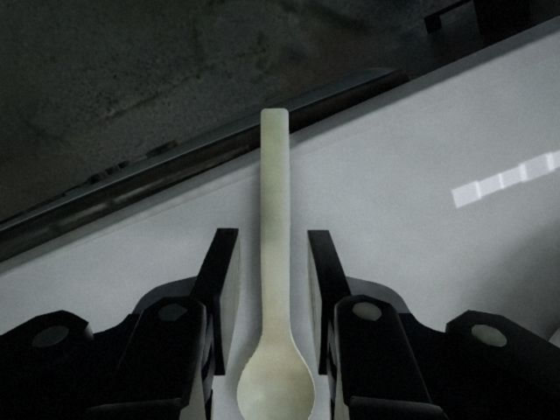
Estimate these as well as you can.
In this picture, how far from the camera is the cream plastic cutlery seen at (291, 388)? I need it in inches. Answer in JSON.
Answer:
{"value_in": 6.2}
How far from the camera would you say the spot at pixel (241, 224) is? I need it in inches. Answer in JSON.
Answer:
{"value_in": 5.2}
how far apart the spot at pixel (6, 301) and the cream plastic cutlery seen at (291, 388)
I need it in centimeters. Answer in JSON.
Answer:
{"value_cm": 13.4}
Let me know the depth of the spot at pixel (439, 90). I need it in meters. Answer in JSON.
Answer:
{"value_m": 0.116}
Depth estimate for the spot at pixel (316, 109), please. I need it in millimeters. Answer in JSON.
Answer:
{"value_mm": 157}
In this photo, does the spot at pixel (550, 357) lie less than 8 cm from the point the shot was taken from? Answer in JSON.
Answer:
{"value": true}
